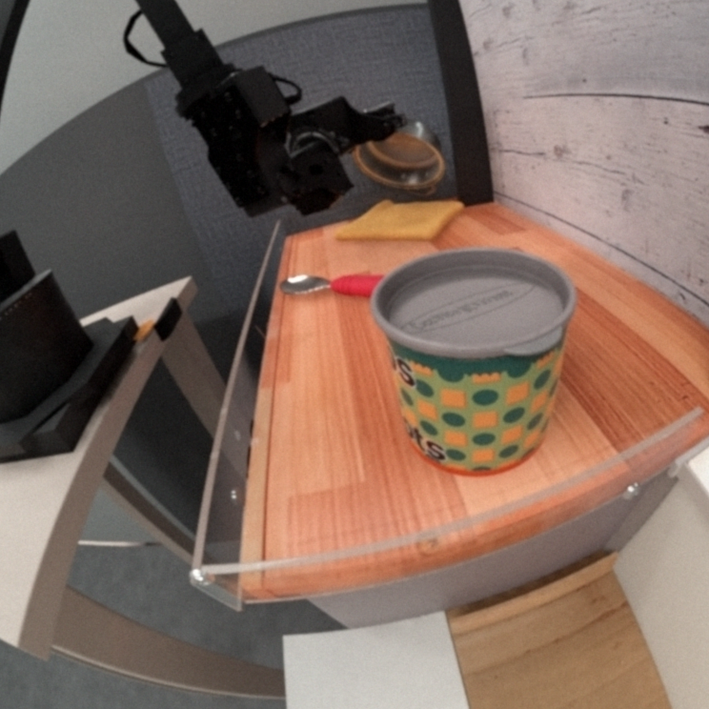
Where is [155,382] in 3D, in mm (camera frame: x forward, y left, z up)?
(550, 341, -51)

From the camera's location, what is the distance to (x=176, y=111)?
0.157 metres

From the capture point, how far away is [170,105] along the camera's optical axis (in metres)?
0.321

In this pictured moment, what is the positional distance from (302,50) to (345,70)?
0.058m

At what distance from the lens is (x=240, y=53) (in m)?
0.300

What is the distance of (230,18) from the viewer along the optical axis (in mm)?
276

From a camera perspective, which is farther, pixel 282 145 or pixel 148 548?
pixel 148 548

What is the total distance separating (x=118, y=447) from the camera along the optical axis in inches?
24.88

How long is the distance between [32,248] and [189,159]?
0.308m

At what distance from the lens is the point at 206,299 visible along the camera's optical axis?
0.479m

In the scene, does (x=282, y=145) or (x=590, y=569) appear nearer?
(x=590, y=569)

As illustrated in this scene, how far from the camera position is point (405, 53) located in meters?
0.321

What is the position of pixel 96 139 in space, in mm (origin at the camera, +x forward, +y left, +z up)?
(322, 339, 278)

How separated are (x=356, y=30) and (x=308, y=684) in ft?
1.943

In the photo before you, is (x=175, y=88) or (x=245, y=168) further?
(x=175, y=88)

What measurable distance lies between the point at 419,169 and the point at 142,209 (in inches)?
14.27

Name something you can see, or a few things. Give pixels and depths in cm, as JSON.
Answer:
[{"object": "spoon", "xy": [310, 283], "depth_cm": 28.2}, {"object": "yellow towel", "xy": [390, 221], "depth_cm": 34.8}]

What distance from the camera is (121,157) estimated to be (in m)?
0.345
